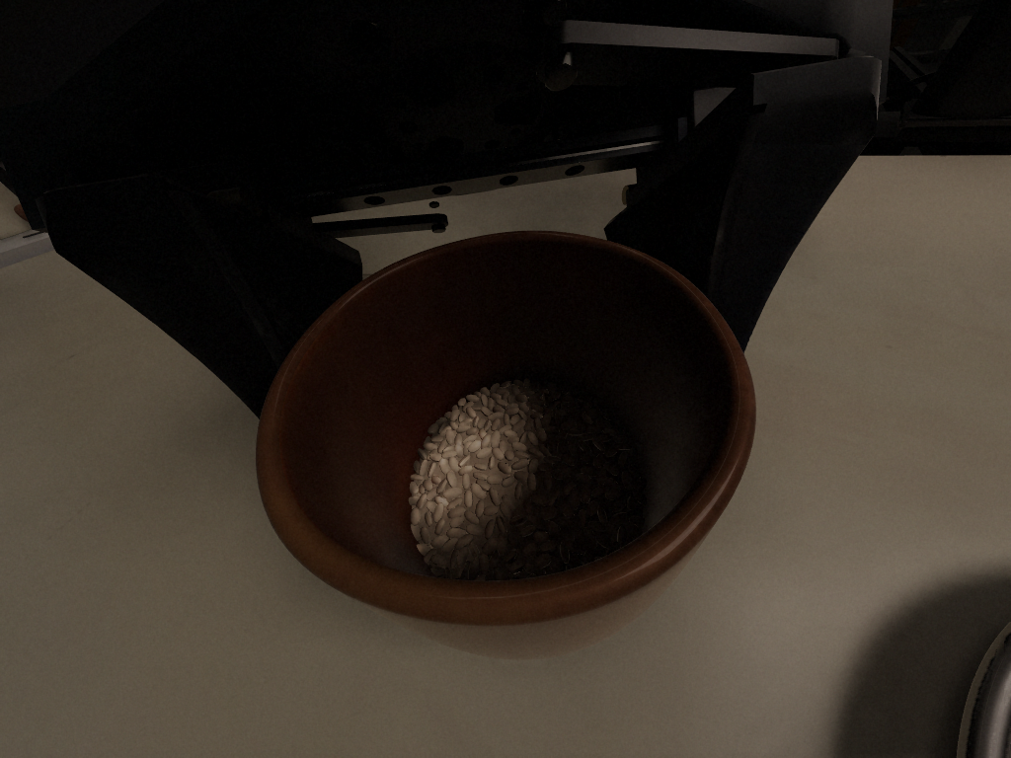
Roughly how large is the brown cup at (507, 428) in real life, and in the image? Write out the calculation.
Physical span ≈ 6.1 cm
Edges: (392, 621), (619, 243)
Span in the image = √((619 − 392)² + (621 − 243)²) = 441 px
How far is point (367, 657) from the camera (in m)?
0.09
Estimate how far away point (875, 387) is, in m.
0.12
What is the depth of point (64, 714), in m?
0.09
